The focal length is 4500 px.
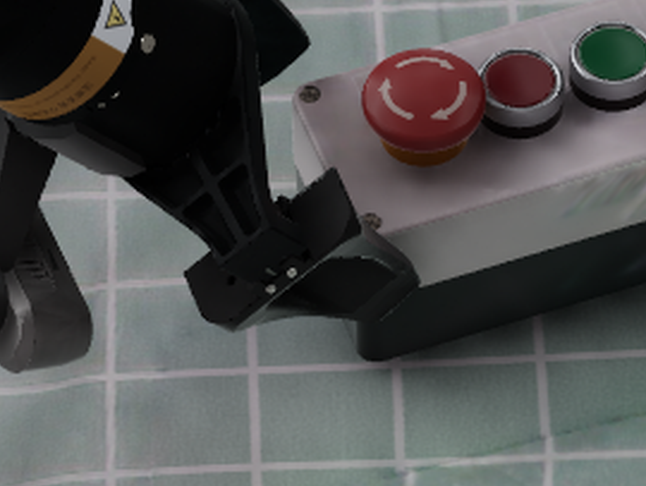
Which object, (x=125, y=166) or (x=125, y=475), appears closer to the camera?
(x=125, y=166)

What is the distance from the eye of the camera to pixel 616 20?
1399 mm

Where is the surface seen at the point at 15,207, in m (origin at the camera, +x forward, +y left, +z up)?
(1.283, 0.088, 0.010)

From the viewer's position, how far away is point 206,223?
128.1cm

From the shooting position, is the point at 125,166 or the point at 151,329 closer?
the point at 125,166

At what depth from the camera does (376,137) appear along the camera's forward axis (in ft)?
4.50

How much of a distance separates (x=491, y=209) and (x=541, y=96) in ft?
0.13

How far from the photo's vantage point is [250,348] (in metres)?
1.40

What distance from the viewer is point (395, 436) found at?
4.520 feet

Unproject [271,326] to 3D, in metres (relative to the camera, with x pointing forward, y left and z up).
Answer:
(1.405, 0.016, -0.026)

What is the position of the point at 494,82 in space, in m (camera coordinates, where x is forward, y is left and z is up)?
(1.368, -0.052, 0.049)

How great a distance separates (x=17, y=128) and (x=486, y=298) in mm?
183

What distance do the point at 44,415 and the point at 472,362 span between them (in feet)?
0.44

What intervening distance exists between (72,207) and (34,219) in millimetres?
128

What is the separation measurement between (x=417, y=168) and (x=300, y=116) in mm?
42

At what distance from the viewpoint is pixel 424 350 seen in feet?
4.59

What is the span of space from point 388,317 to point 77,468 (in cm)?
10.6

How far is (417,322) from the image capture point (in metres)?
1.39

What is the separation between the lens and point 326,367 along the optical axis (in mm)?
1395

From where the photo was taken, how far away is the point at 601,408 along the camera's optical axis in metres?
1.38
